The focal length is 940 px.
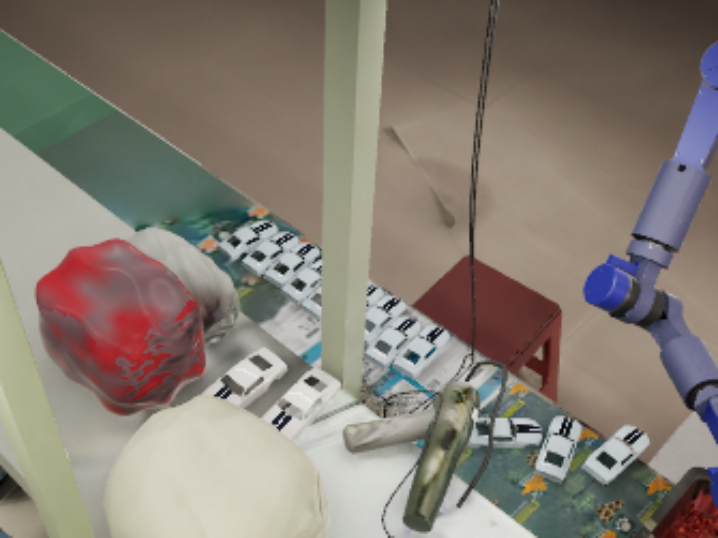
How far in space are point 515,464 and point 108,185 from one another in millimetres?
1077

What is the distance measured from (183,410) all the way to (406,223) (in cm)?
208.9

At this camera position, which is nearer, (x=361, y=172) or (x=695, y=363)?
(x=361, y=172)

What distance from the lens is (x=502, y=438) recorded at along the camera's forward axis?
1642 millimetres

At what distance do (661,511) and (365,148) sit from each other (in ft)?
2.670

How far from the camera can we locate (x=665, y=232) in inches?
55.96

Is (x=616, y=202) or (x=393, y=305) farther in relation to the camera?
(x=616, y=202)

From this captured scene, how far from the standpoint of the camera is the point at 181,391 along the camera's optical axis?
124.4 cm

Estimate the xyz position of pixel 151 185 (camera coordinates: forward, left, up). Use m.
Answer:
(2.076, 0.463, 0.186)

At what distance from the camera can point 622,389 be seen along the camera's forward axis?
2.654 meters

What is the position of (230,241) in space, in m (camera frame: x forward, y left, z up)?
(1.960, 0.270, 0.058)

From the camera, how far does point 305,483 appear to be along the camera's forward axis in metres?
1.018

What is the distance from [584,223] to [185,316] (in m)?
2.182

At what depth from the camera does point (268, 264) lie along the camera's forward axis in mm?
1891

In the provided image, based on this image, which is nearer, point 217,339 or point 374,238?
point 217,339

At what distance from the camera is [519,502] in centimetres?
155.4

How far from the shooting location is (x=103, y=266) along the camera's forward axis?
1173mm
